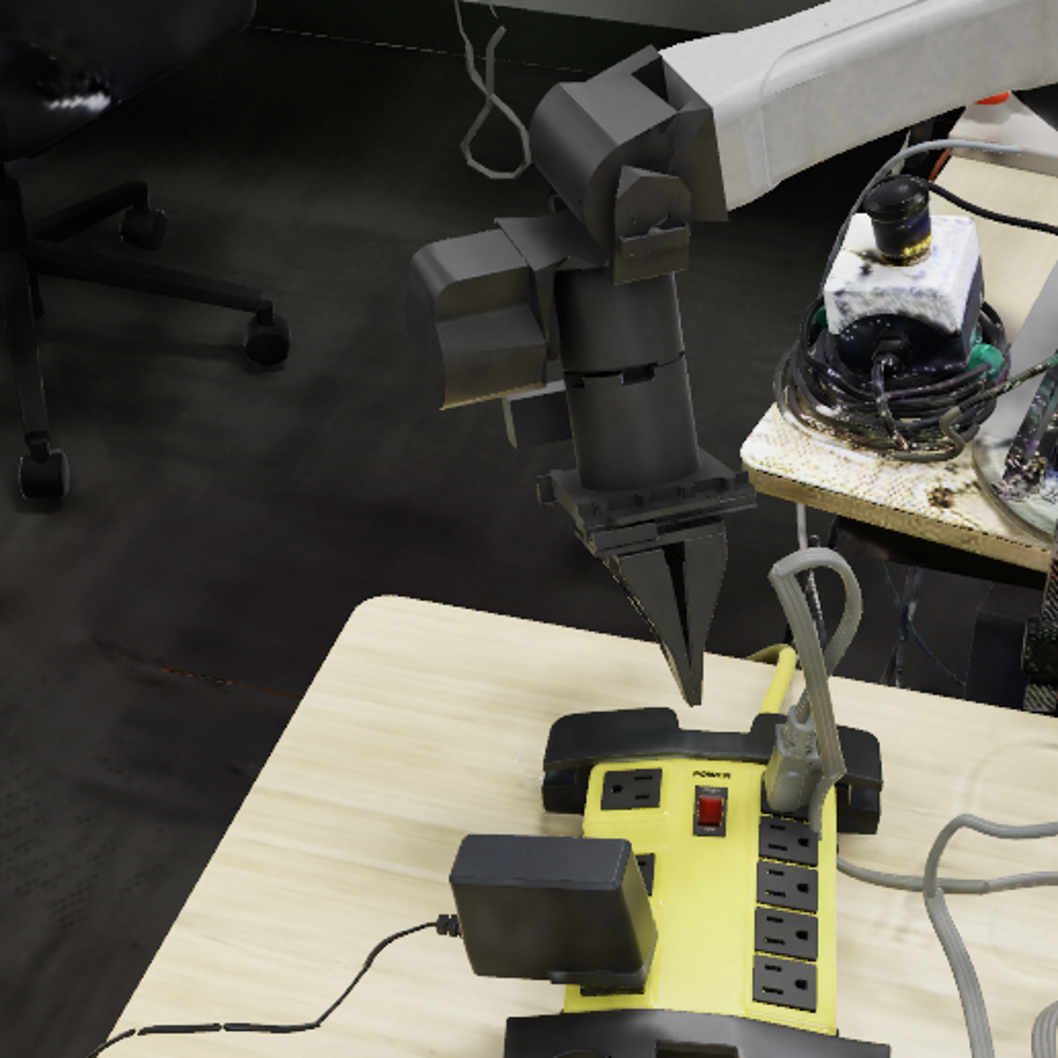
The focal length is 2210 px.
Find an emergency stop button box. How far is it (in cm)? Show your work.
Pixel: (874, 306)
Edges: (904, 178), (904, 375)
Apparent size = 375 - 178 = 197 px
Physical size ≈ 11.3 cm
Distance from the camera = focal length · physical size / apparent size = 2210 · 11.3 / 197 = 126.8 cm
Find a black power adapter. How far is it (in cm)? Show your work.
Pixel: (519, 886)
Edges: (455, 904), (654, 917)
Apparent size = √((654 - 455)² + (917 - 904)²) = 199 px
Physical size ≈ 8.5 cm
Distance from the camera = focal length · physical size / apparent size = 2210 · 8.5 / 199 = 94.4 cm
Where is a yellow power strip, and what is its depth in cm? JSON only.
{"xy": [751, 954], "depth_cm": 95.5}
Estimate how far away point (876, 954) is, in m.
1.01
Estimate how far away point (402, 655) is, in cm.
118.3
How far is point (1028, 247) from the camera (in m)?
1.49
